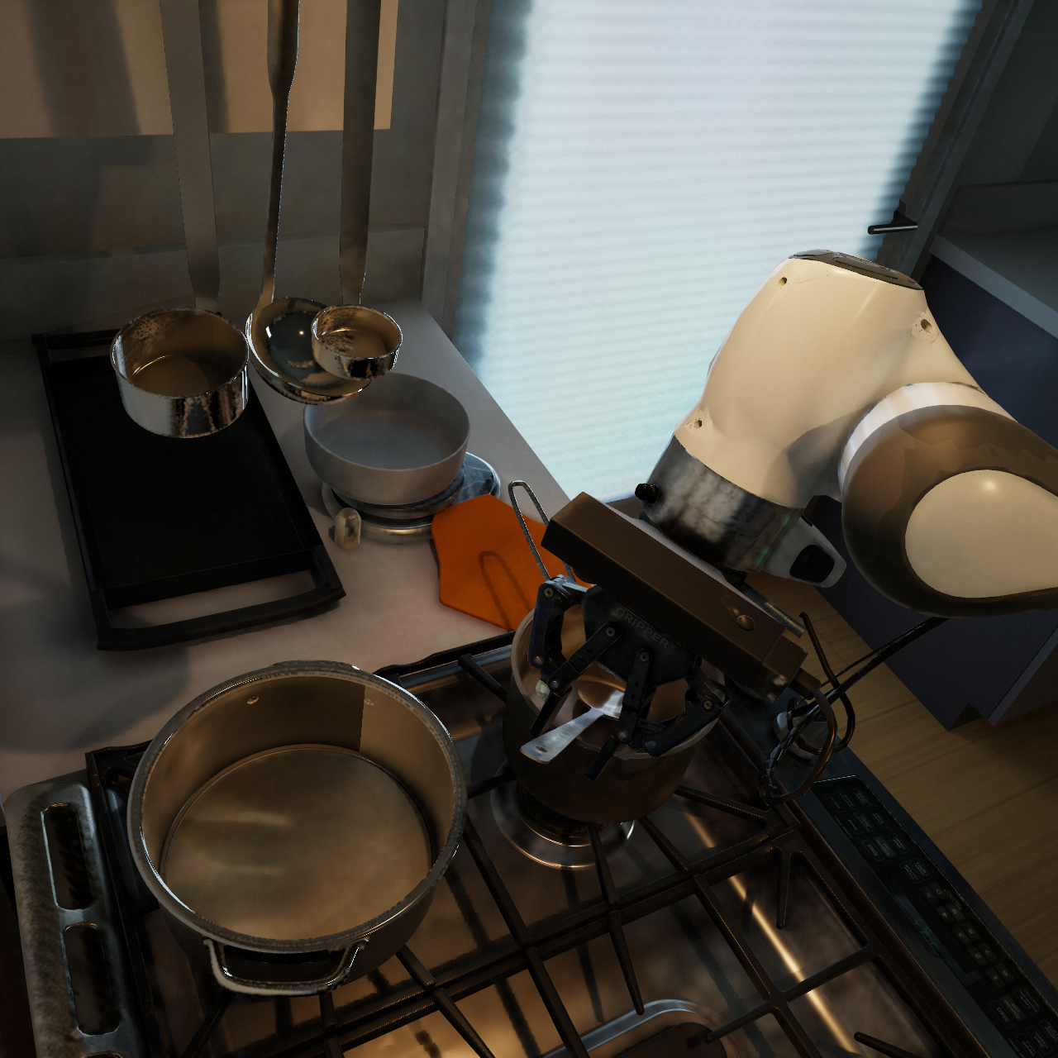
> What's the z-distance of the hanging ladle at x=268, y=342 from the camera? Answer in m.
0.596 m
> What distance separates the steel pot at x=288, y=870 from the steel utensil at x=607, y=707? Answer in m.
0.300 m
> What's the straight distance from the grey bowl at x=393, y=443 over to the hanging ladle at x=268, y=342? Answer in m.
0.508 m
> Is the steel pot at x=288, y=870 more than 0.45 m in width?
no
